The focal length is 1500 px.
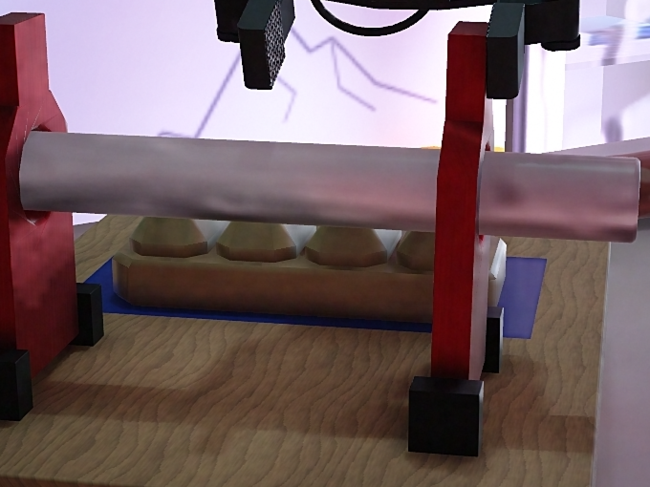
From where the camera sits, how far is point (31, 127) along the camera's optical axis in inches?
16.25

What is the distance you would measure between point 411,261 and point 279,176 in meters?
0.093

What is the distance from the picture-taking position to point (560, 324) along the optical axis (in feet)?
1.559

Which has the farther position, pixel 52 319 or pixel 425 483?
pixel 52 319

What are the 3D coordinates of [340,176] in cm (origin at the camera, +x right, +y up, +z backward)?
(0.4, 1.8, -39.4)

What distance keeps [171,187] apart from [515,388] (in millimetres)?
113

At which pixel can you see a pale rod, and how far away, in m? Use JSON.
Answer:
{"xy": [262, 184], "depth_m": 0.397}

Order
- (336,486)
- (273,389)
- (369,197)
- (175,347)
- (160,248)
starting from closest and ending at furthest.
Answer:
(336,486), (369,197), (273,389), (175,347), (160,248)

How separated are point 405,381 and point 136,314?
0.103 m

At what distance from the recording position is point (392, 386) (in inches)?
16.82

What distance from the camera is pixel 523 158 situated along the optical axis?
1.277ft

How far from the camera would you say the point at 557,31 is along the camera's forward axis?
39.2cm

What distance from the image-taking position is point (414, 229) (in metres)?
0.398

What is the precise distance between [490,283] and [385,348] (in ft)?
0.143

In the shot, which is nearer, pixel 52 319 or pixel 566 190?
pixel 566 190

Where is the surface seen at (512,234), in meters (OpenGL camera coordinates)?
(0.049, 0.002, -0.392)

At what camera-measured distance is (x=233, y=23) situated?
0.409 m

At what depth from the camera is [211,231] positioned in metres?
0.503
